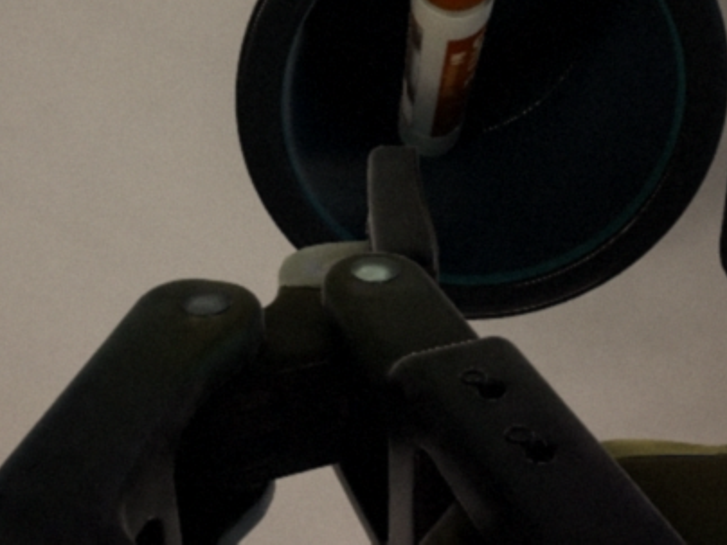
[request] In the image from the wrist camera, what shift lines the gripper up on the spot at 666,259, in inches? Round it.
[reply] right: 3; down: 4
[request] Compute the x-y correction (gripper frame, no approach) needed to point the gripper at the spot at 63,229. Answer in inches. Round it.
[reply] left: 5; down: 3
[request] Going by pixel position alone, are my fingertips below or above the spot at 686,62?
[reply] below
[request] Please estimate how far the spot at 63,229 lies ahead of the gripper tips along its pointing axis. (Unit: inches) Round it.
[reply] 6
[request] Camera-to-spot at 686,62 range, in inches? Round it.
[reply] 9
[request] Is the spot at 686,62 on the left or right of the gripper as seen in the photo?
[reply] right
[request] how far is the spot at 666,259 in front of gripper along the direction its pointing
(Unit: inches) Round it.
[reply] 6
